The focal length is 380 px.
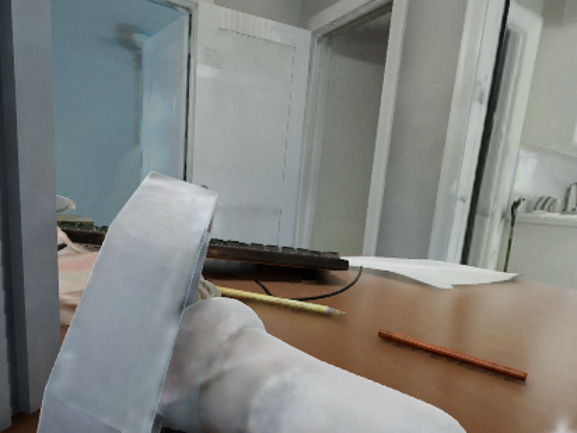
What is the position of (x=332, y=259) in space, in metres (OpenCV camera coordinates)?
(0.050, 0.057, 0.437)

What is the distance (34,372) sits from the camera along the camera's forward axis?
13.5cm

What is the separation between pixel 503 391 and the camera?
192 millimetres

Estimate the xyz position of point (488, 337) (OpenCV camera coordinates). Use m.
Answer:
(0.154, 0.097, 0.287)

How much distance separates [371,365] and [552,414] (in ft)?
0.286

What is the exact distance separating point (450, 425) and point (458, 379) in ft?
0.398

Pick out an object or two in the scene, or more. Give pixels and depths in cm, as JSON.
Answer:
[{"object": "reddish-orange rod", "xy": [472, 362], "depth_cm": 21.9}, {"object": "pencil", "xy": [329, 311], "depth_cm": 30.1}, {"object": "white cylinder", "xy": [240, 379], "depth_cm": 11.5}, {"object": "black keyboard", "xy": [324, 261], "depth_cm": 43.5}, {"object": "white paper", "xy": [469, 275], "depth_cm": 57.6}]

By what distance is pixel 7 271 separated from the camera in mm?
131

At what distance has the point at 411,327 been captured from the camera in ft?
0.969

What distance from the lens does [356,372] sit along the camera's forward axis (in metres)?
0.200

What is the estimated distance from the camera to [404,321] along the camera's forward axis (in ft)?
1.017

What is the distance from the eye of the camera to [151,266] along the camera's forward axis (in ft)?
0.290

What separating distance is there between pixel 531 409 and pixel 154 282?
0.622 ft

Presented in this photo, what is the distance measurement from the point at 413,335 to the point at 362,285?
179 millimetres

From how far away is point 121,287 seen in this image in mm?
85
